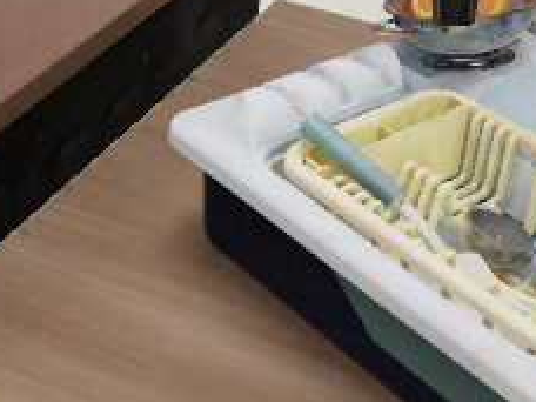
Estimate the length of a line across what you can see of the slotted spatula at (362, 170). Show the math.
Real size ~ 10.3 cm
Edge pixels: (288, 103), (441, 241)
Apparent size = sqrt((441 - 288)**2 + (241 - 103)**2) = 206 px
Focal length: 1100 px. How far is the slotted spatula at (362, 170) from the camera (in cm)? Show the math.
Depth = focal length * real size / apparent size = 1100 * 10.3 / 206 = 55.0 cm
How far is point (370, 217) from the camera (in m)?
0.513
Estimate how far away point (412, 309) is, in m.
0.468
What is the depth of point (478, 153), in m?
0.608
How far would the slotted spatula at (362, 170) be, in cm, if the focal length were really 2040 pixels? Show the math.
Depth = focal length * real size / apparent size = 2040 * 10.3 / 206 = 102.0 cm
